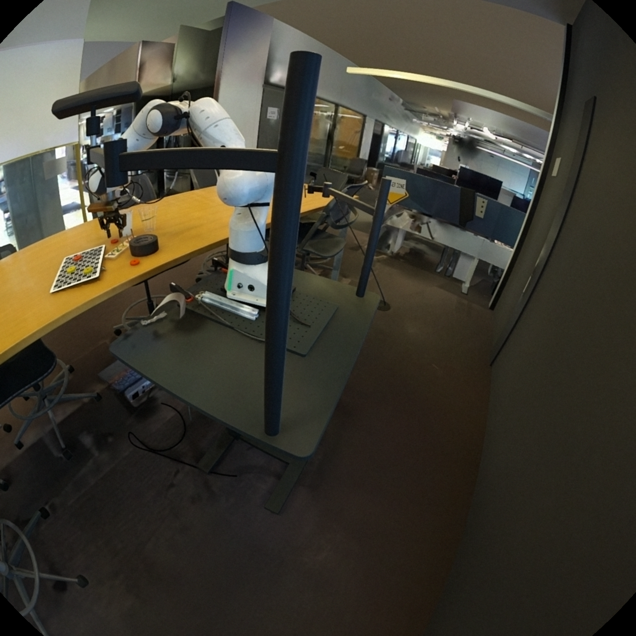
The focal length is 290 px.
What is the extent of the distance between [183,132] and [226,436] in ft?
4.58

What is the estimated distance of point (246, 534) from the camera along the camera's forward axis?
104.1cm

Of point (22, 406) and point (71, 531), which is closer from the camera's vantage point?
point (71, 531)

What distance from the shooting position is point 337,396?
2.123 feet

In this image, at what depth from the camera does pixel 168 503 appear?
1.08m

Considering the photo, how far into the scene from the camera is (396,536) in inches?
43.33

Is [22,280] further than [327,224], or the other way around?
[327,224]

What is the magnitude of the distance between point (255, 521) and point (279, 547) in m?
0.17

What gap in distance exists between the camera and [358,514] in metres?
1.20

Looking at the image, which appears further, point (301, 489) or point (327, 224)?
point (327, 224)

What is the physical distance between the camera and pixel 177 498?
1.11 metres

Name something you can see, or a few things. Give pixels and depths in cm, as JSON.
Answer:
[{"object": "black tape roll", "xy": [148, 248], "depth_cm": 93.2}]

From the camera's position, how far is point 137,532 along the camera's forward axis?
90.4 cm

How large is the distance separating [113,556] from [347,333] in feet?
4.84

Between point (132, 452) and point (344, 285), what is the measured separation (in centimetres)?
141.5

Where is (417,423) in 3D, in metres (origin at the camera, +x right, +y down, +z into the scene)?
(0.637, 0.679, 1.702)

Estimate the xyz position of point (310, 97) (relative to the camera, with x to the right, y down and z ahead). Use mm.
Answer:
(-7, -210, 220)

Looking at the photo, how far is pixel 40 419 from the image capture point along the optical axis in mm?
1173
